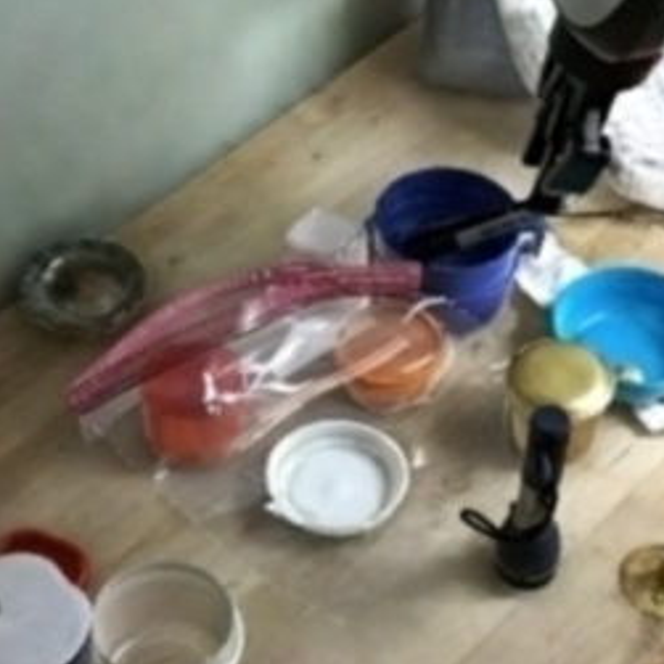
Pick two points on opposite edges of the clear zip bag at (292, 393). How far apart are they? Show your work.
Physical size ≈ 24.0 cm
Endpoints: (197, 288), (428, 544)
Apparent size = √((428 − 197)² + (544 − 288)²) = 345 px
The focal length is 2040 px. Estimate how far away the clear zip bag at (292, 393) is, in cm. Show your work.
Depth = focal length × physical size / apparent size = 2040 × 24.0 / 345 = 141.9 cm
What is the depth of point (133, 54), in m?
1.481
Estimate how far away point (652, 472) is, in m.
1.418
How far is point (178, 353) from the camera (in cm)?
136.1
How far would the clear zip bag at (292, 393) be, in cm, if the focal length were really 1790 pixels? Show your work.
Depth = focal length × physical size / apparent size = 1790 × 24.0 / 345 = 124.5 cm
